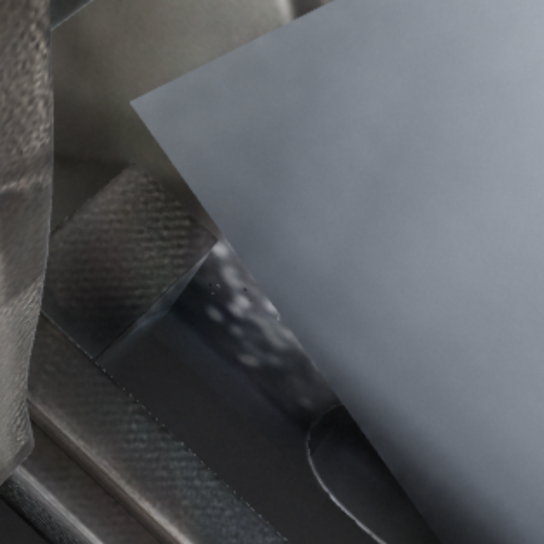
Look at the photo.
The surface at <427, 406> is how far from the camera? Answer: 424 millimetres
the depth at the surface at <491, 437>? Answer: 412 millimetres
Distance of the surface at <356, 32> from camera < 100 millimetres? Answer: no
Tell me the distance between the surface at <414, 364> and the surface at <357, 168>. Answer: 92 millimetres
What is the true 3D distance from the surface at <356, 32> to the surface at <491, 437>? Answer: 175 millimetres
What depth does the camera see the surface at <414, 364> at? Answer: 411 millimetres
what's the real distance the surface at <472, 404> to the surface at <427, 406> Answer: 24 millimetres
